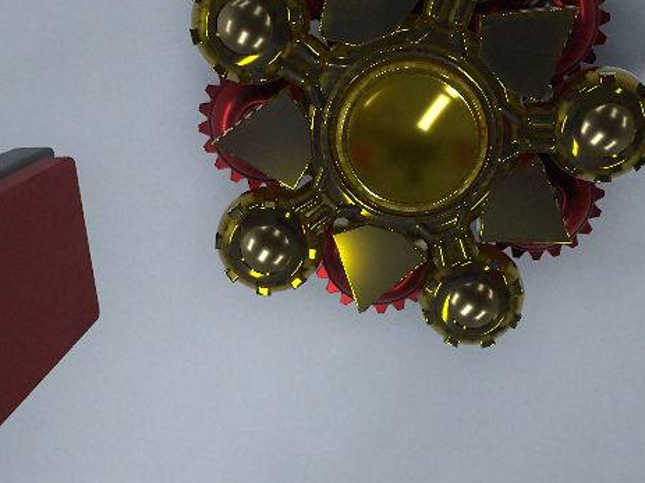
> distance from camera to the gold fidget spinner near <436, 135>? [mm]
117
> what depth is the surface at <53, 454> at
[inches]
6.9
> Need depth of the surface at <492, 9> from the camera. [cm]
12.4
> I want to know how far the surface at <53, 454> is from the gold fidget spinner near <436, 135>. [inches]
4.5
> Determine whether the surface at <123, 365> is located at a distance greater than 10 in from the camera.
no
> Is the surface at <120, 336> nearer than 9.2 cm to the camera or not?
no
